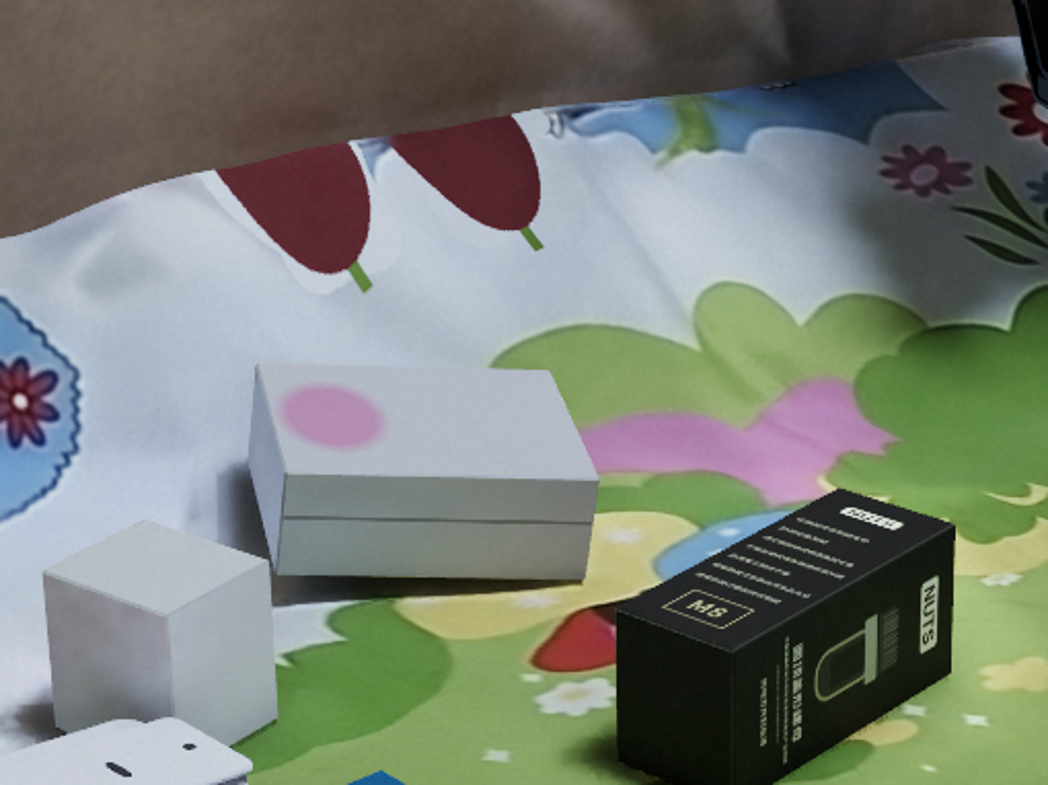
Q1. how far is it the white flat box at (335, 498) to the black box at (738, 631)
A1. ~131 mm

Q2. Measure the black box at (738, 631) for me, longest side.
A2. ~93 mm

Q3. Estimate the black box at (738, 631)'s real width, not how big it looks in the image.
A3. ~51 mm

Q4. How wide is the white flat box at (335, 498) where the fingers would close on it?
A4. ~94 mm

